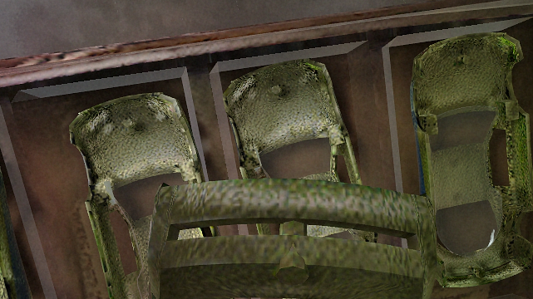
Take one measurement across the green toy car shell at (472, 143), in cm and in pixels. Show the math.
Physical size ≈ 12.7 cm
Endpoints: (462, 35), (486, 283)
Size in pixels = √((486 - 462)² + (283 - 35)²) = 249 px
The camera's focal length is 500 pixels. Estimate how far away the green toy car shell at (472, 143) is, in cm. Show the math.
Distance from the camera = focal length · physical size / size in pixels = 500 · 12.7 / 249 = 25.5 cm
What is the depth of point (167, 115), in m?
0.231
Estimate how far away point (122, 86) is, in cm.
23.2
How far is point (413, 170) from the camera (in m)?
0.262
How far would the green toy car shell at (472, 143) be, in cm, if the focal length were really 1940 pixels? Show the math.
Distance from the camera = focal length · physical size / size in pixels = 1940 · 12.7 / 249 = 98.9 cm
